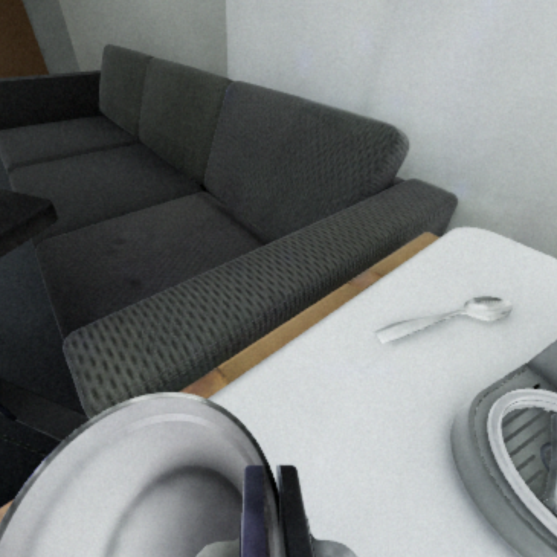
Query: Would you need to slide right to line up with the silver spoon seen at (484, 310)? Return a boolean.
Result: True
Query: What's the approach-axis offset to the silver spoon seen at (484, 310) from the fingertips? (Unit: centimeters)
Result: 20.2 cm in the pointing direction.
